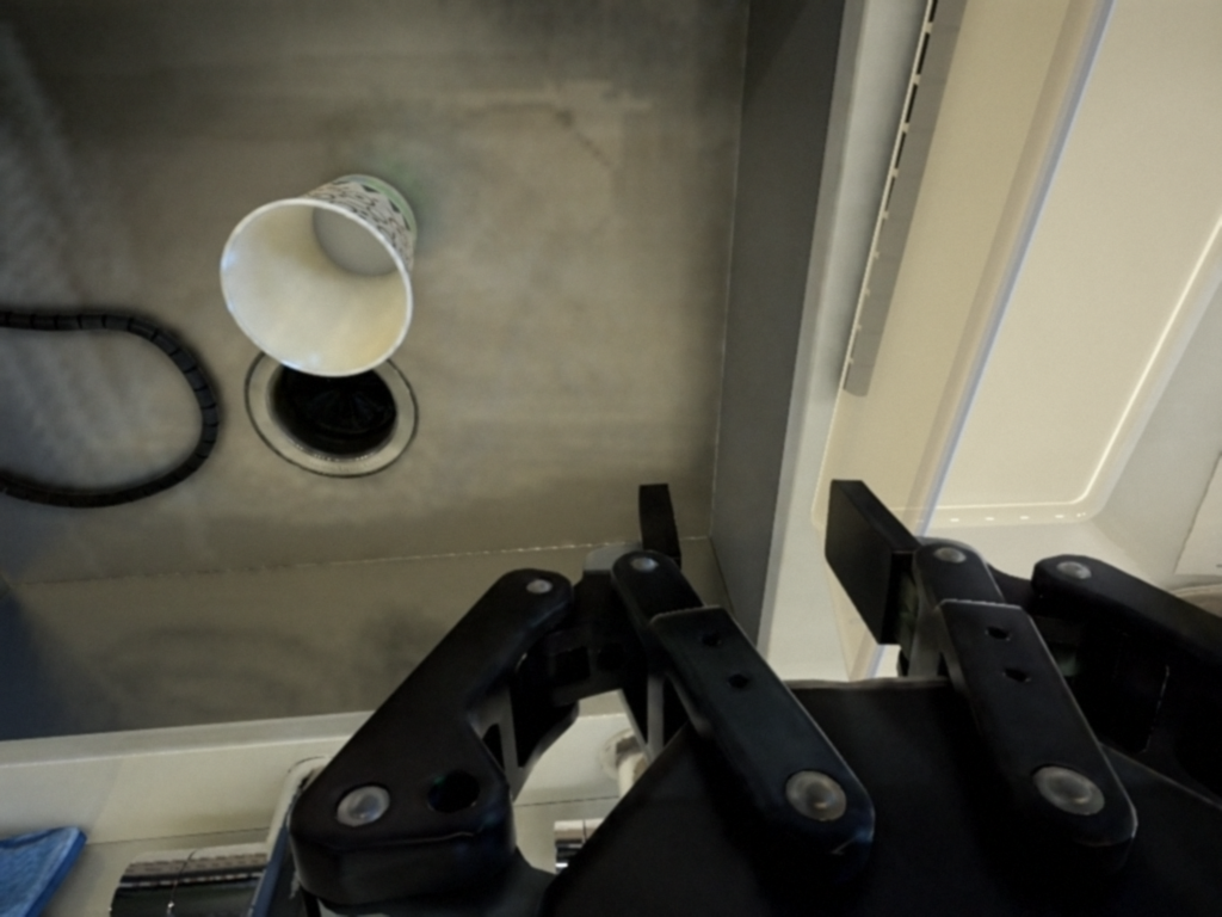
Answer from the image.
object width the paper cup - 9.5 cm
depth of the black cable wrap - 45.3 cm
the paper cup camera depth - 40.4 cm
